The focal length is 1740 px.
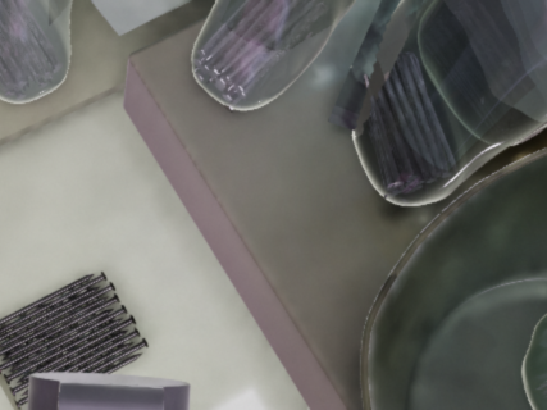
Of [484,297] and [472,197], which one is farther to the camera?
[484,297]

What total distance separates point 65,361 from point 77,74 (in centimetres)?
17.4

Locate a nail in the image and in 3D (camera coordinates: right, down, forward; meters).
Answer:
[39,340], at (-0.131, 0.076, 0.973)

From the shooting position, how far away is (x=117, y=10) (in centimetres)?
97.5

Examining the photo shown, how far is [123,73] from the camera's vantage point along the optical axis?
1.03 metres

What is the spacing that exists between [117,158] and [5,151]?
0.07m

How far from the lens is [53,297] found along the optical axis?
0.98 metres

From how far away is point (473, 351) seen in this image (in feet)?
3.05

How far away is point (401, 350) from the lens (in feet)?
2.97

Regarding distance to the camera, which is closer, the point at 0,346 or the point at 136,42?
the point at 0,346

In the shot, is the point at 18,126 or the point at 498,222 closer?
the point at 498,222

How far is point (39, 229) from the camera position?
1.00 metres

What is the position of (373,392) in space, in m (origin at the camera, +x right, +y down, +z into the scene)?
(0.049, 0.093, 0.859)

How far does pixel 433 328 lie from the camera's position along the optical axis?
0.93 metres

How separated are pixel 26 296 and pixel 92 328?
0.04m

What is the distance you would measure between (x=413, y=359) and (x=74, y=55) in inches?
11.03

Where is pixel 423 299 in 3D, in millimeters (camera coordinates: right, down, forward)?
(78, 49, 909)

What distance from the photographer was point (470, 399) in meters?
0.92
